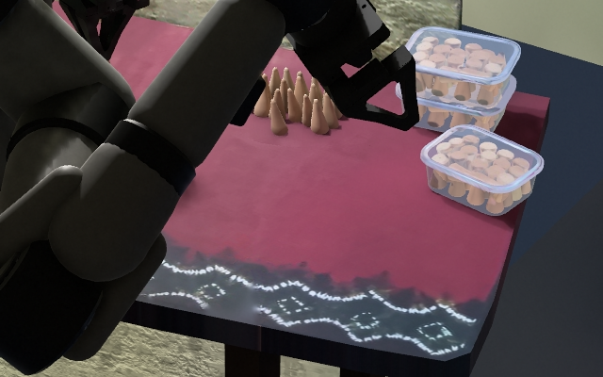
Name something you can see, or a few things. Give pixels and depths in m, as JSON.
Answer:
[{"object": "filled clear container", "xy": [485, 98], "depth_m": 2.547}, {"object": "standing tan incense cone", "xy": [305, 121], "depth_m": 2.592}]

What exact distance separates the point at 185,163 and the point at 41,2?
269 mm

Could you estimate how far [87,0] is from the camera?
245.3cm

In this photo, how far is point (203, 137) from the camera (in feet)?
5.41

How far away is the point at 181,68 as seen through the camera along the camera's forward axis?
1654 mm

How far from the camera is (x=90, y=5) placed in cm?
244.9

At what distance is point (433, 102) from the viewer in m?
2.56

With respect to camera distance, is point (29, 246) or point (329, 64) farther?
point (329, 64)

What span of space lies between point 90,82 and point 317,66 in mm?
177

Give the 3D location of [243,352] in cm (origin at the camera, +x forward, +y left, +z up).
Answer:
(237.6, 5.6, -15.9)

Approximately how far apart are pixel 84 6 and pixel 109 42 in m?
0.07

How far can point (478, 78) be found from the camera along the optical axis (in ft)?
8.30

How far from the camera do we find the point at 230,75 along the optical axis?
1.66 meters

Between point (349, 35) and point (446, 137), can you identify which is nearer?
point (349, 35)

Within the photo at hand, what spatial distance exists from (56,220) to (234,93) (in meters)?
0.15

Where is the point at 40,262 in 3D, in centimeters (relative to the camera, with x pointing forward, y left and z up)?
(163.2, 17.4, -4.9)

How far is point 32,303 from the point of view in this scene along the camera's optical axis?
1.63 metres

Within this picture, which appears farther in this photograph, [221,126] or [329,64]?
[329,64]
